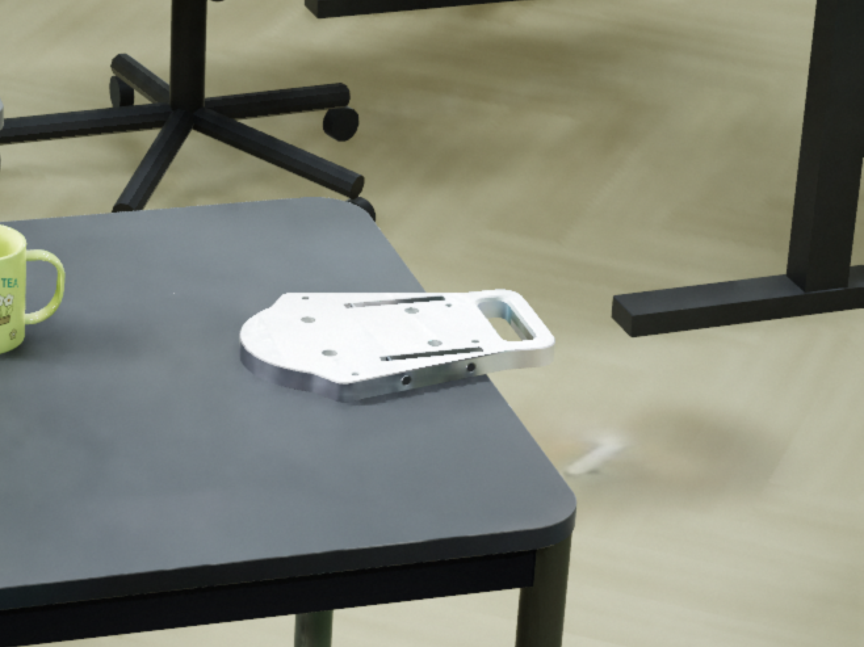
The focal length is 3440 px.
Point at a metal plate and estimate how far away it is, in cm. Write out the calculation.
Position in the image: (309, 339)
Edges: (239, 348), (555, 344)
Size in pixels = √((555 − 239)² + (348 − 344)²) = 316 px
True size ≈ 28.7 cm
Distance = focal length × true size / size in pixels = 3440 × 28.7 / 316 = 312.4 cm
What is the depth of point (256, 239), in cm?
333.2
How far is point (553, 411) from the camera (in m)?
4.650
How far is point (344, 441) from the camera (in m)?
2.963
